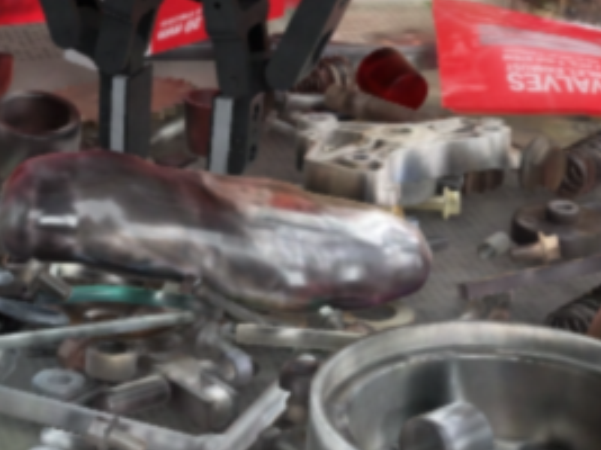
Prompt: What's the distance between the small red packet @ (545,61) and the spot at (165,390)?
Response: 14.3 in

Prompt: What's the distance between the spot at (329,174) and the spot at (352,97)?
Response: 5.0 in

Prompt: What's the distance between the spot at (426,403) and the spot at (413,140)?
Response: 8.8 in

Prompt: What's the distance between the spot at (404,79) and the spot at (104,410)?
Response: 12.7 in

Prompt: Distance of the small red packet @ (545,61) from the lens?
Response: 43.6 in

